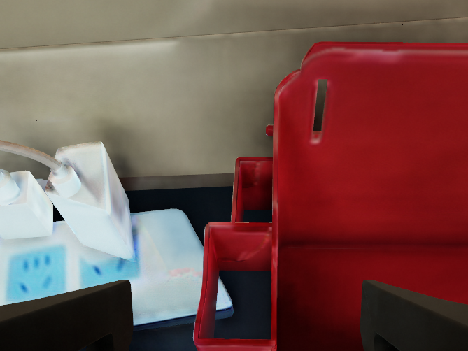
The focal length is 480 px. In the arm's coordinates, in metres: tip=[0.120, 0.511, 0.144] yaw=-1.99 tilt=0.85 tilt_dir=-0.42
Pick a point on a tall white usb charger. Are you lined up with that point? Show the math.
Tall white usb charger: pixel (98, 196)
Going straight down, the gripper lands: below the image
Offset right in the image ~ -0.080 m
Offset up in the image ~ 0.086 m
Image right, in the arm's axes = (cos(yaw), sin(yaw)) = (cos(-1.99), sin(-1.99)) = (-0.407, -0.913)
Image up, in the arm's axes = (-sin(yaw), cos(yaw)) = (0.913, -0.407)
Move = offset right * image right + offset up * image up = -0.080 * (-0.407, -0.913) + 0.086 * (0.913, -0.407) = (0.111, 0.038) m
New position = tip + move = (0.120, 0.511) + (0.111, 0.038) = (0.231, 0.549) m
Distance to move = sqrt(0.111**2 + 0.038**2) = 0.117 m
Lined up (within 0.02 m)? 0.117 >= 0.02, so no
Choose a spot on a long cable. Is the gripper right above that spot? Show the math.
Long cable: pixel (36, 154)
Going straight down, the gripper lands: below the image
Offset right in the image ~ -0.097 m
Offset up in the image ~ 0.086 m
Image right, in the arm's axes = (cos(yaw), sin(yaw)) = (cos(-1.99), sin(-1.99)) = (-0.407, -0.913)
Image up, in the arm's axes = (-sin(yaw), cos(yaw)) = (0.913, -0.407)
Move = offset right * image right + offset up * image up = -0.097 * (-0.407, -0.913) + 0.086 * (0.913, -0.407) = (0.118, 0.054) m
New position = tip + move = (0.120, 0.511) + (0.118, 0.054) = (0.238, 0.565) m
Distance to move = sqrt(0.118**2 + 0.054**2) = 0.130 m
Lined up (within 0.02 m)? 0.130 >= 0.02, so no
